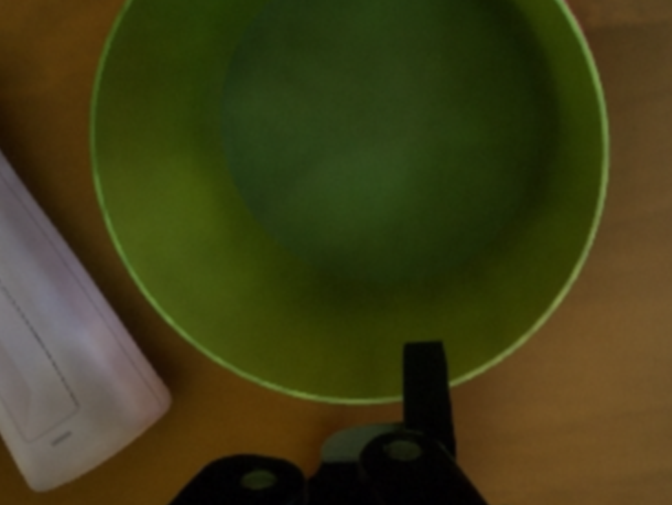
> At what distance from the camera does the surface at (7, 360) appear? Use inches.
About 11.2 inches from the camera.
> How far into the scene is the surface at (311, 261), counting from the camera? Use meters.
Approximately 0.265 meters.
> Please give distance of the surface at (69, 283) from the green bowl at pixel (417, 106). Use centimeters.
The distance is about 11.9 centimeters.
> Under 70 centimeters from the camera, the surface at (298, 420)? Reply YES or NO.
YES.
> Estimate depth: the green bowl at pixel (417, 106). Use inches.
Looks like 9.7 inches.
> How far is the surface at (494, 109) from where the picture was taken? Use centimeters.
Close to 24.3 centimeters.
